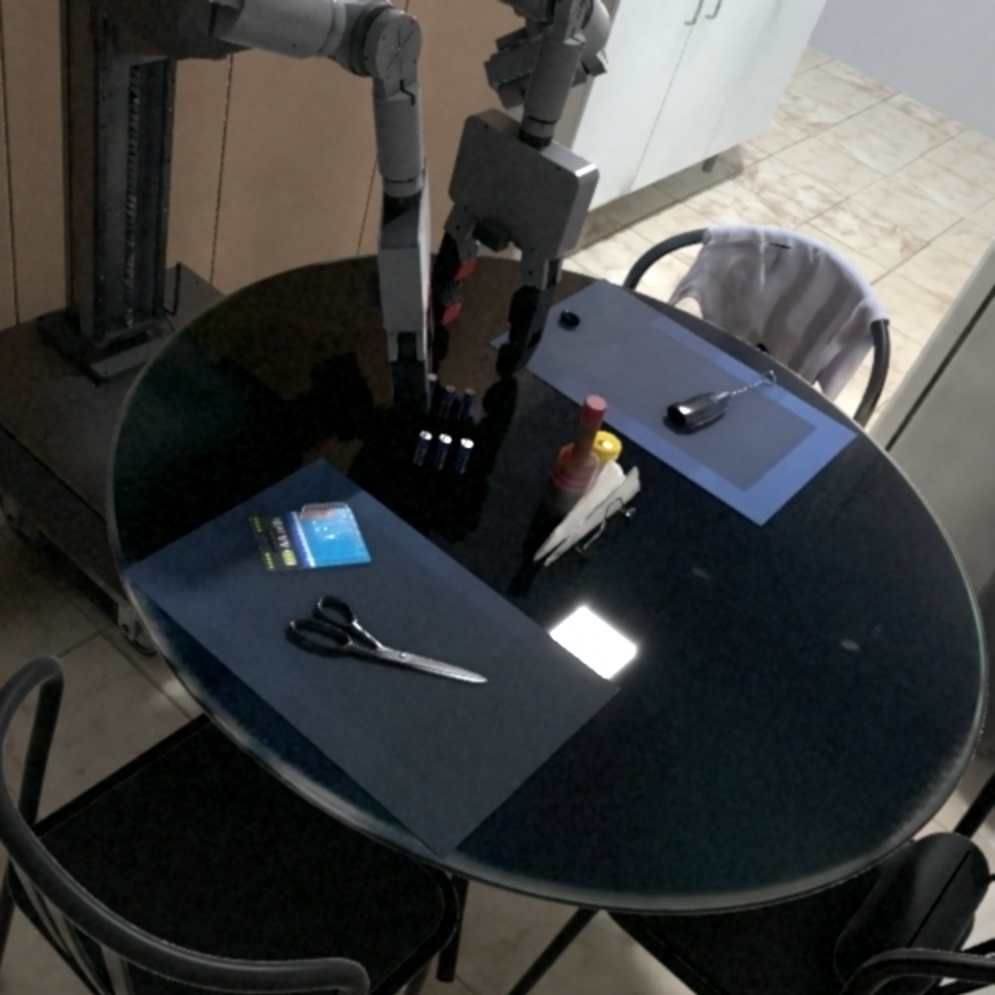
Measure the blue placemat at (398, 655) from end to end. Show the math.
True size ~ 44.8 cm
Edges: (233, 508), (531, 774)
Size in the image = sqrt((531 - 233)**2 + (774 - 508)**2) = 399 px
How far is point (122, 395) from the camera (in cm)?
184.6
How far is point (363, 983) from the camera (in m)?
0.977
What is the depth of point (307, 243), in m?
2.504
